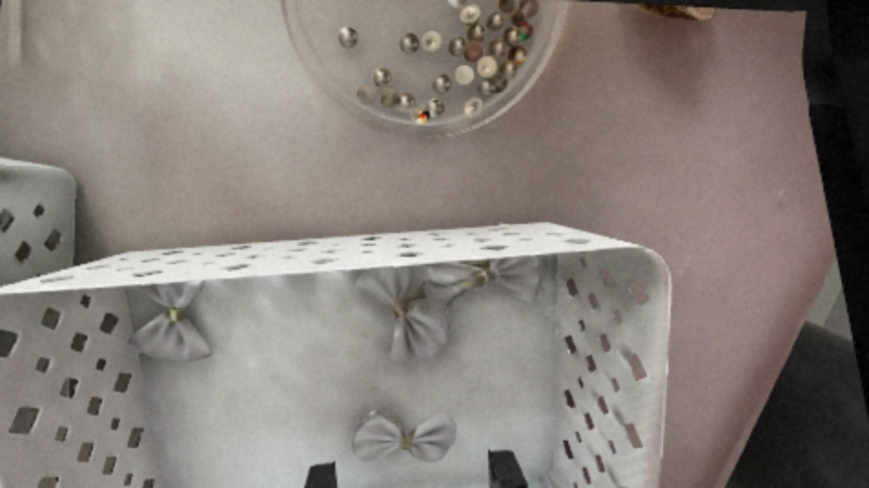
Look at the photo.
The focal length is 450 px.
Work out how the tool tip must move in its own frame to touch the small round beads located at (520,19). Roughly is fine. right: 4 centimetres; up: 16 centimetres; forward: 3 centimetres
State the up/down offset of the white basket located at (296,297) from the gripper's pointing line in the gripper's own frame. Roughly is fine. up: 6 centimetres
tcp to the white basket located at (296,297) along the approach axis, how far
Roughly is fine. 3 centimetres
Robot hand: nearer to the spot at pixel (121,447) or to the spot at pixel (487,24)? the spot at pixel (121,447)
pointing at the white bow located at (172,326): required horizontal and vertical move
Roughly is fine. left: 9 centimetres; up: 5 centimetres
